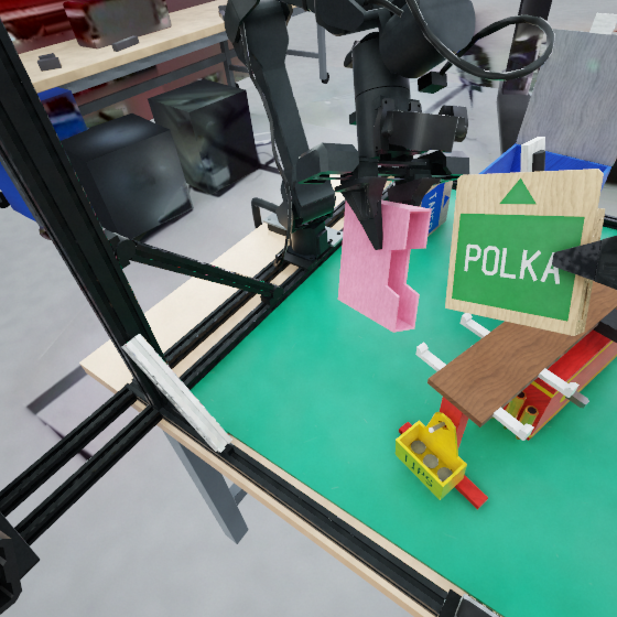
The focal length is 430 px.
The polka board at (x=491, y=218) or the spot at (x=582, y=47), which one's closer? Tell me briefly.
The polka board at (x=491, y=218), it seems.
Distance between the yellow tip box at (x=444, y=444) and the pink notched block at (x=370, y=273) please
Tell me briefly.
Best guess: 0.20 m.
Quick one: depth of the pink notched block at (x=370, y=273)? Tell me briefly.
Looks like 0.47 m.
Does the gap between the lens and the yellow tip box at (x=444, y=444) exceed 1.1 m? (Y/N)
N
